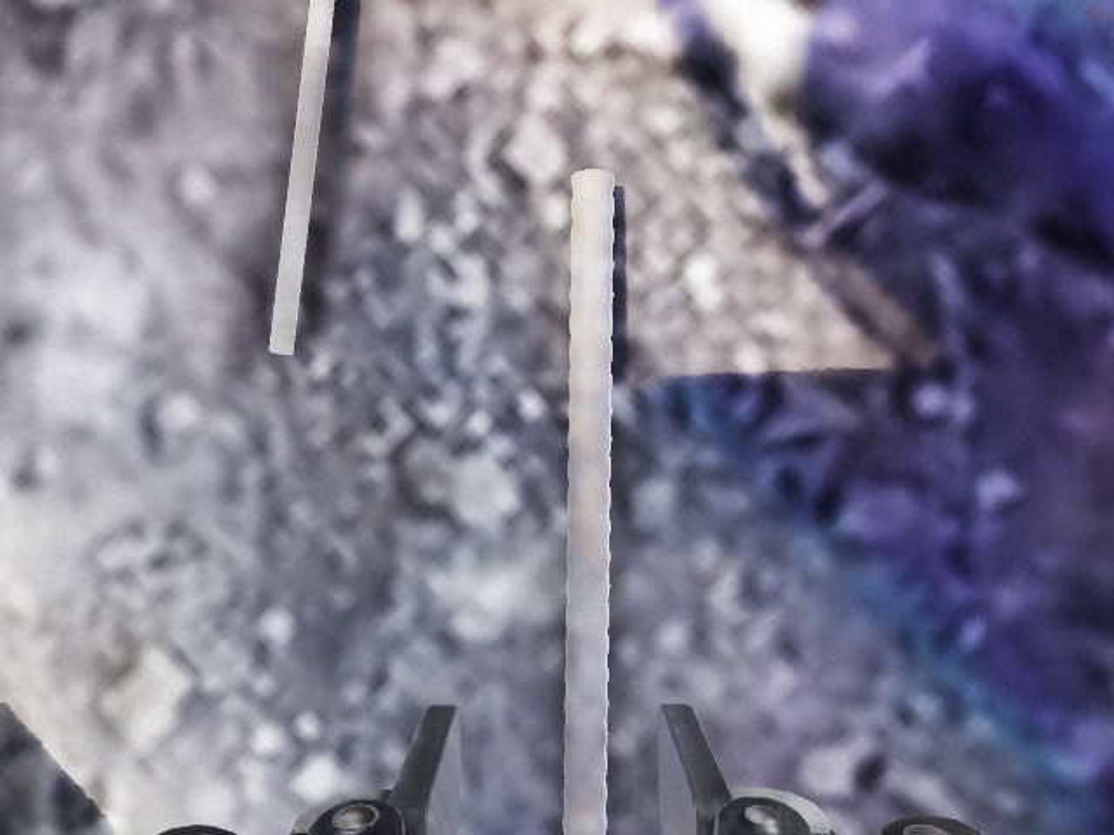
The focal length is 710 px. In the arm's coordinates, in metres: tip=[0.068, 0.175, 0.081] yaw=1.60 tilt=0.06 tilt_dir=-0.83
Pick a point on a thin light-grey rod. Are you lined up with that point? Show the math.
Thin light-grey rod: pixel (305, 131)
Where the gripper would land: (562, 717)
Gap right in the picture ≈ -0.053 m
Gap up in the picture ≈ 0.121 m
Picture right, in the arm's axes = (cos(yaw), sin(yaw)) = (cos(1.60), sin(1.60)) = (-0.029, 1.000)
Picture up, in the arm's axes = (-sin(yaw), cos(yaw)) = (-1.000, -0.029)
Move = gap right × picture right + gap up × picture up = -0.053 × (-0.029, 1.000) + 0.121 × (-1.000, -0.029) = (-0.119, -0.057) m
Goal = tip + move = (0.068, 0.175) + (-0.119, -0.057) = (-0.051, 0.118) m
Distance to move = √((-0.119)² + (-0.057)²) = 0.132 m
Lined up (within 0.02 m)? 0.132 ≥ 0.02, so no
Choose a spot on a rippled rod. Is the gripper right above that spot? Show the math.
Rippled rod: pixel (590, 618)
Where the gripper would land: (562, 717)
Gap right in the picture ≈ 0.006 m
Gap up in the picture ≈ 0.023 m
Picture right, in the arm's axes = (cos(yaw), sin(yaw)) = (cos(1.60), sin(1.60)) = (-0.029, 1.000)
Picture up, in the arm's axes = (-sin(yaw), cos(yaw)) = (-1.000, -0.029)
Move = gap right × picture right + gap up × picture up = 0.006 × (-0.029, 1.000) + 0.023 × (-1.000, -0.029) = (-0.023, 0.005) m
Goal = tip + move = (0.068, 0.175) + (-0.023, 0.005) = (0.045, 0.180) m
Distance to move = √((-0.023)² + 0.005²) = 0.024 m
Lined up (within 0.02 m)? 0.024 ≥ 0.02, so no
